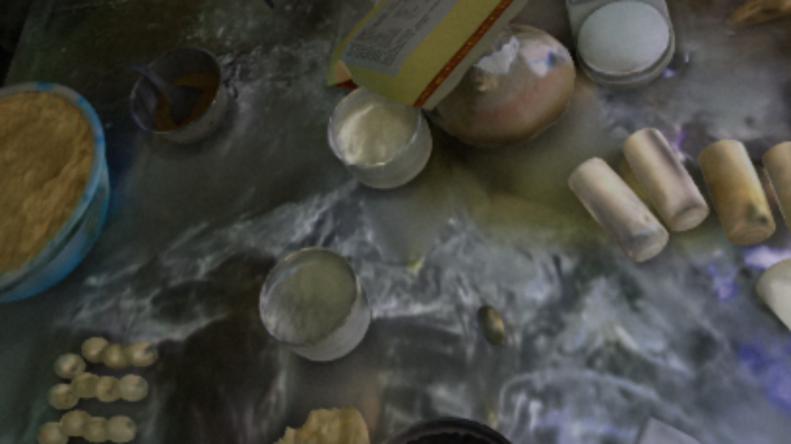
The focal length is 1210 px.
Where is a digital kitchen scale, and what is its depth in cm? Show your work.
Location: (609, 45)
Endpoints: (574, 41), (668, 16)
Size in pixels = √((668 - 574)² + (41 - 16)²) = 97 px
True size ≈ 14.9 cm
Depth = focal length × true size / size in pixels = 1210 × 14.9 / 97 = 185.9 cm
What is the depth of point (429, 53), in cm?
184.2
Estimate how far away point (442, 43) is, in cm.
184.1
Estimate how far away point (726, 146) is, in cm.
170.7
